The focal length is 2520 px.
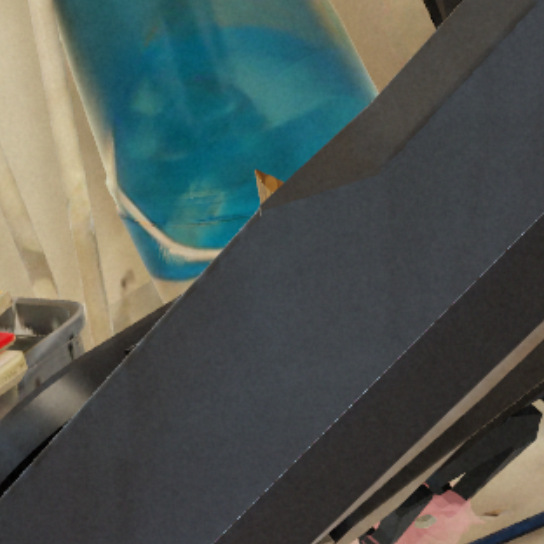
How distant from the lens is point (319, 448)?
2.599 ft

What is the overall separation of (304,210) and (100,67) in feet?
2.63

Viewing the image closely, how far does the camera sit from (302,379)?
2.574 feet

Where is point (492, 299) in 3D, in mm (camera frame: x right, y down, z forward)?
(65, 8, 748)

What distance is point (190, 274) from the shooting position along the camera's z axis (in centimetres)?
158.5

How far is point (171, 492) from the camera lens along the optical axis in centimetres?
82.6

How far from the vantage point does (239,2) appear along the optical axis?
153.2cm

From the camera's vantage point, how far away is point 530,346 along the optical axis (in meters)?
0.80

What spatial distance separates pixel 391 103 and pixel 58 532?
0.20 metres

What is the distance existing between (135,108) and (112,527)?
72.9 cm

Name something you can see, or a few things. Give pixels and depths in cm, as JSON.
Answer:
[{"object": "pink flower clip", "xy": [438, 530], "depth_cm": 120.8}]

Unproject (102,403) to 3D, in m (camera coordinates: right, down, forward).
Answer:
(-0.056, 0.043, 0.831)

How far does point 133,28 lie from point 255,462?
2.467 feet

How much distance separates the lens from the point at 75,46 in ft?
5.13

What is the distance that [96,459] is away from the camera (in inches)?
33.04
